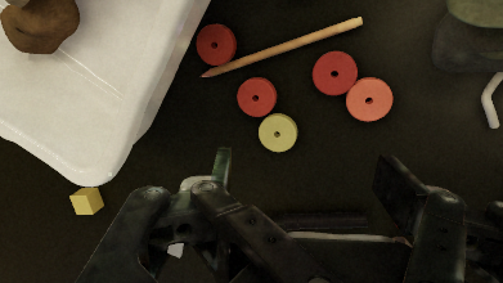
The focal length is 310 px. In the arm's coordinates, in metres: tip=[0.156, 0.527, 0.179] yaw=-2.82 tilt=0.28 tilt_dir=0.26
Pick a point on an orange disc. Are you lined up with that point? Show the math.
Orange disc: pixel (355, 106)
Where the gripper would land: (317, 103)
Gap right in the picture ≈ 0.032 m
Gap up in the picture ≈ 0.003 m
Picture right, in the arm's axes = (cos(yaw), sin(yaw)) = (cos(-2.82), sin(-2.82)) = (-0.949, -0.316)
Picture up, in the arm's axes = (-sin(yaw), cos(yaw)) = (0.316, -0.949)
Move = gap right × picture right + gap up × picture up = 0.032 × (-0.949, -0.316) + 0.003 × (0.316, -0.949) = (-0.029, -0.013) m
New position = tip + move = (0.156, 0.527) + (-0.029, -0.013) = (0.127, 0.514) m
Distance to move = √((-0.029)² + (-0.013)²) = 0.032 m
Lined up (within 0.02 m)? 0.032 ≥ 0.02, so no
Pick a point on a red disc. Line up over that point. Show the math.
Red disc: pixel (340, 81)
Where the gripper would land: (317, 103)
Gap right in the picture ≈ 0.016 m
Gap up in the picture ≈ 0.023 m
Picture right, in the arm's axes = (cos(yaw), sin(yaw)) = (cos(-2.82), sin(-2.82)) = (-0.949, -0.316)
Picture up, in the arm's axes = (-sin(yaw), cos(yaw)) = (0.316, -0.949)
Move = gap right × picture right + gap up × picture up = 0.016 × (-0.949, -0.316) + 0.023 × (0.316, -0.949) = (-0.008, -0.027) m
New position = tip + move = (0.156, 0.527) + (-0.008, -0.027) = (0.148, 0.500) m
Distance to move = √((-0.008)² + (-0.027)²) = 0.028 m
Lined up to begin with (within 0.02 m)? 0.028 ≥ 0.02, so no
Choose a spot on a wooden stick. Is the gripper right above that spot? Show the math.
Wooden stick: pixel (270, 52)
Where the gripper would land: (317, 103)
Gap right in the picture ≈ -0.046 m
Gap up in the picture ≈ 0.043 m
Picture right, in the arm's axes = (cos(yaw), sin(yaw)) = (cos(-2.82), sin(-2.82)) = (-0.949, -0.316)
Picture up, in the arm's axes = (-sin(yaw), cos(yaw)) = (0.316, -0.949)
Move = gap right × picture right + gap up × picture up = -0.046 × (-0.949, -0.316) + 0.043 × (0.316, -0.949) = (0.057, -0.026) m
New position = tip + move = (0.156, 0.527) + (0.057, -0.026) = (0.213, 0.501) m
Distance to move = √(0.057² + (-0.026)²) = 0.063 m
Lined up (within 0.02 m)? 0.063 ≥ 0.02, so no
